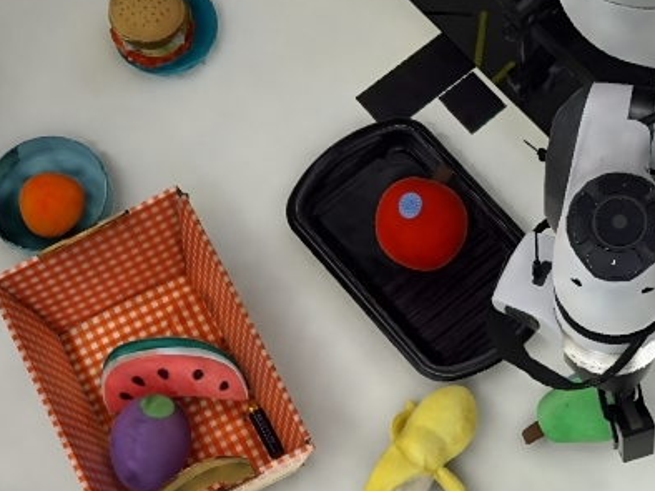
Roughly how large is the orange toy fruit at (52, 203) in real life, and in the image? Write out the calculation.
Physical size ≈ 5.6 cm
Edges: (52, 173), (52, 236)
Apparent size = 236 − 173 = 63 px
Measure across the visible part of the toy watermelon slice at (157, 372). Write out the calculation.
Physical size ≈ 11.5 cm
Edges: (101, 378), (237, 365)
Apparent size = √((237 − 101)² + (378 − 365)²) = 137 px
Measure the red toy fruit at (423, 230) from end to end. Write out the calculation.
Physical size ≈ 8.3 cm
Edges: (406, 178), (436, 269)
Apparent size = √((436 − 406)² + (269 − 178)²) = 96 px
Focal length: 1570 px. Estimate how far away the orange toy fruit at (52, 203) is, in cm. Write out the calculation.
Distance from the camera = focal length × physical size ÷ apparent size = 1570 × 5.6 ÷ 63 = 139.6 cm
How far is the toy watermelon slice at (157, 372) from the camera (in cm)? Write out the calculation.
Distance from the camera = focal length × physical size ÷ apparent size = 1570 × 11.5 ÷ 137 = 131.8 cm
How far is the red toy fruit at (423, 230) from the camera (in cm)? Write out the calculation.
Distance from the camera = focal length × physical size ÷ apparent size = 1570 × 8.3 ÷ 96 = 135.7 cm
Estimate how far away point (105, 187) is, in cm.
141.4
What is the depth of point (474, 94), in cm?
146.8
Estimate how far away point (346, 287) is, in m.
1.382
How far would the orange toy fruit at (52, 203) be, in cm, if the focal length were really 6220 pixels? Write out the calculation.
Distance from the camera = focal length × physical size ÷ apparent size = 6220 × 5.6 ÷ 63 = 552.9 cm
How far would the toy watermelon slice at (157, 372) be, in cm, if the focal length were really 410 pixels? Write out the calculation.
Distance from the camera = focal length × physical size ÷ apparent size = 410 × 11.5 ÷ 137 = 34.4 cm
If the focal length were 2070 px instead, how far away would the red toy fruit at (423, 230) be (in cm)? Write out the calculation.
Distance from the camera = focal length × physical size ÷ apparent size = 2070 × 8.3 ÷ 96 = 179.0 cm
